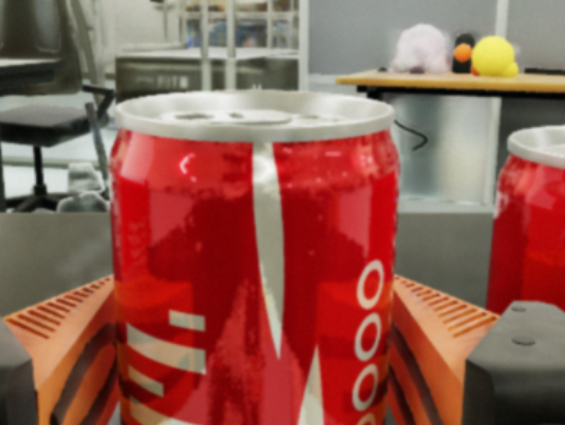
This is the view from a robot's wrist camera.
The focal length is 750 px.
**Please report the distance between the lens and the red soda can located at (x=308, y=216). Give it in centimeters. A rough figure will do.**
That's 12 centimeters.

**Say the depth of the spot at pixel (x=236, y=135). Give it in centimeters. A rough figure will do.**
12 centimeters.

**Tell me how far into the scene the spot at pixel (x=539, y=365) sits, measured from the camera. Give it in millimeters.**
Its depth is about 106 millimeters.

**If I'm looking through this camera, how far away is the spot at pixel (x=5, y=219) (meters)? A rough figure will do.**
That's 0.47 meters.

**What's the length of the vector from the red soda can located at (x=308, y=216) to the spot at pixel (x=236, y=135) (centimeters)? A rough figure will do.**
Somewhere around 2 centimeters.

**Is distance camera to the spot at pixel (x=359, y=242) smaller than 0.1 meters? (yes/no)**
no

